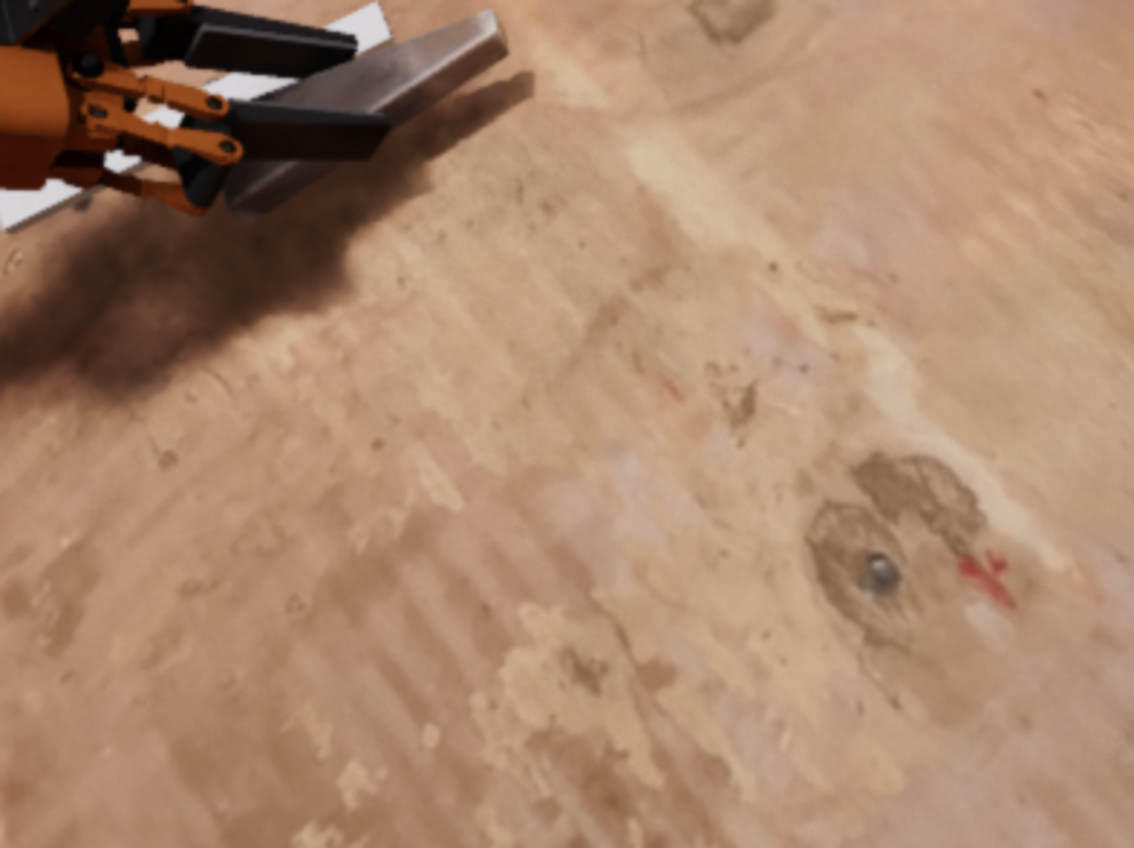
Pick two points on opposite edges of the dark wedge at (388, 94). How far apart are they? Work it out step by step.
Physical size ≈ 3.0 cm
Edges: (372, 52), (400, 126)
Apparent size = √((400 - 372)² + (126 - 52)²) = 79 px
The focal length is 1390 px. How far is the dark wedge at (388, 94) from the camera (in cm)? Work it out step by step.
Depth = focal length × physical size / apparent size = 1390 × 3.0 / 79 = 52.8 cm
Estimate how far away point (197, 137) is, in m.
0.455
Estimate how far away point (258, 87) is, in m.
0.592
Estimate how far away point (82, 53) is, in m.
0.447
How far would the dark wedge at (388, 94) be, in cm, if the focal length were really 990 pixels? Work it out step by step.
Depth = focal length × physical size / apparent size = 990 × 3.0 / 79 = 37.6 cm
